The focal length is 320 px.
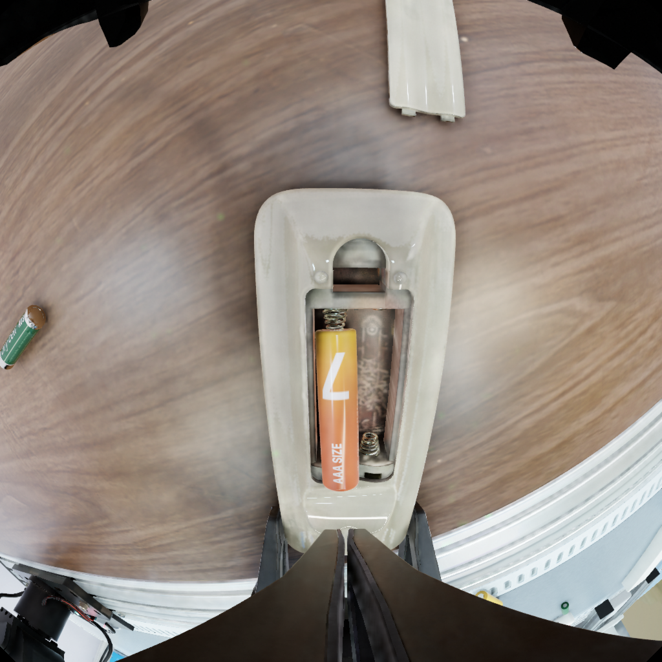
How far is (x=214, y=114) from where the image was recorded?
75 mm

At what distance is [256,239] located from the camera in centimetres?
7.0

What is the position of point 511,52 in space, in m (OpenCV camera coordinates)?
(0.063, -0.098, 0.066)

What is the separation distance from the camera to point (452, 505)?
0.396 ft

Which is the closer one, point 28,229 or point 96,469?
point 28,229

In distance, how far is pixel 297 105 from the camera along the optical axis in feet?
0.246

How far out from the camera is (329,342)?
0.073 m

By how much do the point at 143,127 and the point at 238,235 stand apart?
2.06 inches

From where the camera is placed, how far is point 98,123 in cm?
7.2

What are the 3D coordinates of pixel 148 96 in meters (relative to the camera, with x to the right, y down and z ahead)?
(-0.060, -0.077, 0.071)

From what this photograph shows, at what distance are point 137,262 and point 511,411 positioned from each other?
5.70 inches

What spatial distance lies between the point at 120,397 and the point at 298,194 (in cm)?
10.0

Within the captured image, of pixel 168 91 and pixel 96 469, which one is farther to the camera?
pixel 96 469

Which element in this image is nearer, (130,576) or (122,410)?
(122,410)

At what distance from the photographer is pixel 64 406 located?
10.4 cm

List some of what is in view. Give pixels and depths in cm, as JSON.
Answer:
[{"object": "orange battery", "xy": [333, 345], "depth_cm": 7.3}, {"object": "remote control battery cover", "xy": [414, 24], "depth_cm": 6.3}, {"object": "green battery", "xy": [11, 344], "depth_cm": 8.4}]

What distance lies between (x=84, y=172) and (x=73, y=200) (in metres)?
0.011

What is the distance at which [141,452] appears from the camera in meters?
0.110
